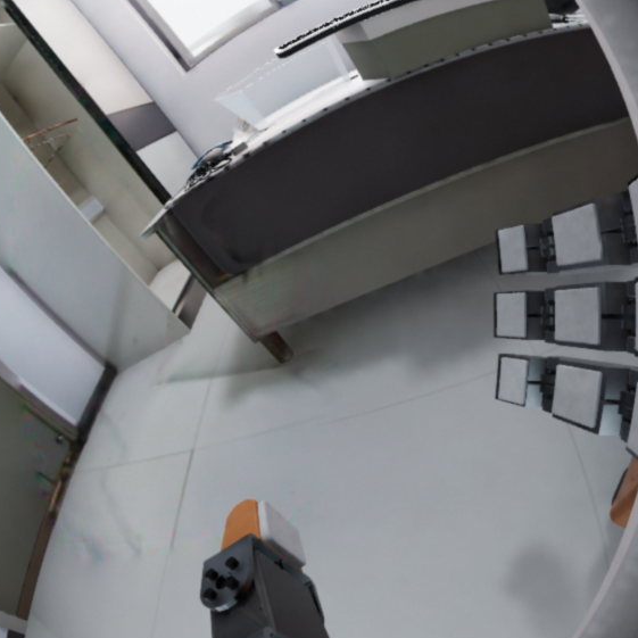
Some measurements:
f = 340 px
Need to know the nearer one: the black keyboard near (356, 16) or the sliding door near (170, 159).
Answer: black keyboard
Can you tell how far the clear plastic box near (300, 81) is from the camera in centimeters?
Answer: 60.1
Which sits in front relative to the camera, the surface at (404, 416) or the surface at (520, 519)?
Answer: surface at (520, 519)
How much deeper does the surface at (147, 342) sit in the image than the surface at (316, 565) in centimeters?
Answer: 83.9
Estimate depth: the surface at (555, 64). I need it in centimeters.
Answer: 36.5
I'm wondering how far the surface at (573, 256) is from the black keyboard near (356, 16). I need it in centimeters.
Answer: 44.6
